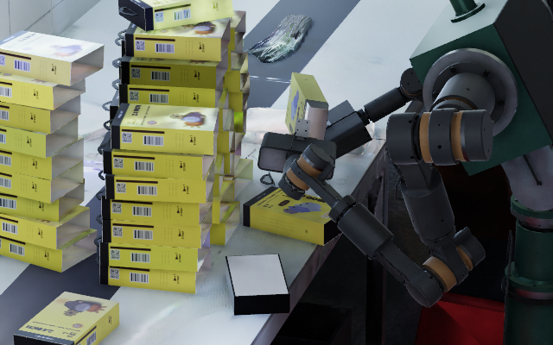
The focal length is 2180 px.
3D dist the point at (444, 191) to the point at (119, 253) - 0.6 m
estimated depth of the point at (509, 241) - 4.1 m
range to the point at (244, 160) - 4.4 m
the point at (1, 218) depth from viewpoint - 4.1 m
